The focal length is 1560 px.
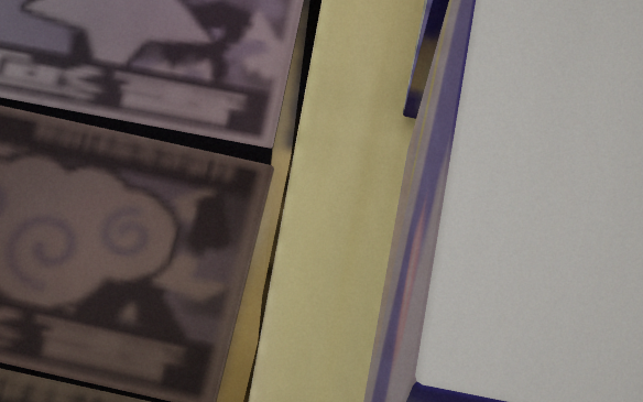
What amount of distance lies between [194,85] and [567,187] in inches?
9.54

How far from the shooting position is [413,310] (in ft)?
0.957

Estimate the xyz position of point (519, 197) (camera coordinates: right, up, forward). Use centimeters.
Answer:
(3.5, 0.1, 27.7)

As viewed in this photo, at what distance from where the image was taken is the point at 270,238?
0.621m

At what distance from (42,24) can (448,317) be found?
277 millimetres

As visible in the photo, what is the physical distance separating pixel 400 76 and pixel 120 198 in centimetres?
9.4

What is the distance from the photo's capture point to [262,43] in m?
0.511

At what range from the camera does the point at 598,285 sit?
0.890 feet

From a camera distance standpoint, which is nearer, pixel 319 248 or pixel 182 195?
pixel 319 248

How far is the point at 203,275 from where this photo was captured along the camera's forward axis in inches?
18.65

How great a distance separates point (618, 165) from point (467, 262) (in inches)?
1.35

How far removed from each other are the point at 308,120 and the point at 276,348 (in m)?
0.073

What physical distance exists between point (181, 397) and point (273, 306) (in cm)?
4.2

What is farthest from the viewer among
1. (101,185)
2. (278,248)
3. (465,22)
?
(101,185)

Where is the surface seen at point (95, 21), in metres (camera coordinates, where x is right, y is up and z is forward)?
(-0.074, 0.059, 0.510)

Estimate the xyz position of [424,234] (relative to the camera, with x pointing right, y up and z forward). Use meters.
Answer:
(0.020, -0.006, 0.303)

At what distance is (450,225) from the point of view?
27.4cm

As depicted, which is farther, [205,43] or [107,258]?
[205,43]

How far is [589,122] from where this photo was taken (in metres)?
0.284

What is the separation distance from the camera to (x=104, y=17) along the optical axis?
51.1 centimetres

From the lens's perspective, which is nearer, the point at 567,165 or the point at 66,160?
the point at 567,165

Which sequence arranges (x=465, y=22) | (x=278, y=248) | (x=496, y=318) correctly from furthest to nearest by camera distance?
1. (x=278, y=248)
2. (x=465, y=22)
3. (x=496, y=318)

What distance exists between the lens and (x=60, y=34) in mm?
507
